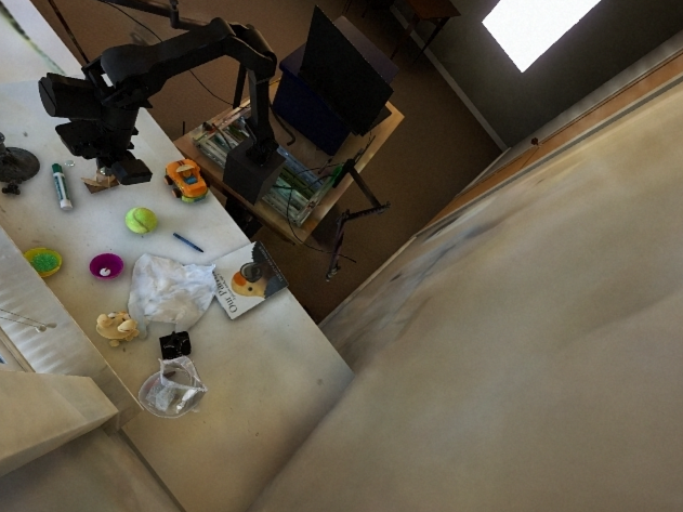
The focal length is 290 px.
Prompt: How far off is the black clamp at pixel (173,342) from the crumpled white sheet at pixel (160,286)? Report lengths in inches.
Response: 6.9 inches.

Prompt: So how far away from us is the black clamp at pixel (173,342) in this picture? Report lengths in inches.
Response: 22.4 inches.

Prompt: Estimate depth: the clear plastic bag at pixel (156,388). Report lengths in inches.
Response: 22.4 inches.

Prompt: Tell me which of the spot at pixel (388,385) and the spot at pixel (262,268) sits nearer to the lens.
Response: The spot at pixel (388,385).

Prompt: hey which is further back, the book at pixel (234,276) or the spot at pixel (354,63)
Response: The spot at pixel (354,63).

